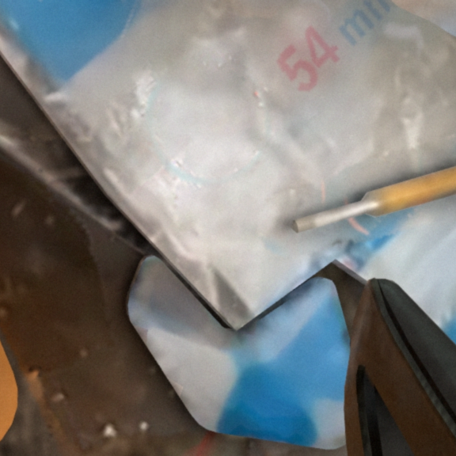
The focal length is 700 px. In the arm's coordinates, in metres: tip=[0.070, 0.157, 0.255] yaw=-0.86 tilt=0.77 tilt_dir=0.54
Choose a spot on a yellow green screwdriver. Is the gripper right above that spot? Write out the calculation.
Yellow green screwdriver: at (387, 199)
Going straight down, the gripper lands at: (66, 250)
Offset right in the picture: about 0.128 m
Offset up in the picture: about 0.020 m
Picture right, in the arm's axes = (cos(yaw), sin(yaw)) = (cos(-0.86), sin(-0.86)) = (0.652, -0.758)
Picture up, in the arm's axes = (-sin(yaw), cos(yaw)) = (0.758, 0.652)
Move = offset right * picture right + offset up * picture up = 0.128 * (0.652, -0.758) + 0.020 * (0.758, 0.652) = (0.099, -0.084) m
New position = tip + move = (0.070, 0.157) + (0.099, -0.084) = (0.169, 0.073) m
Distance to move = sqrt(0.099^2 + (-0.084)^2) = 0.130 m
Lined up (within 0.02 m)? 0.130 >= 0.02, so no
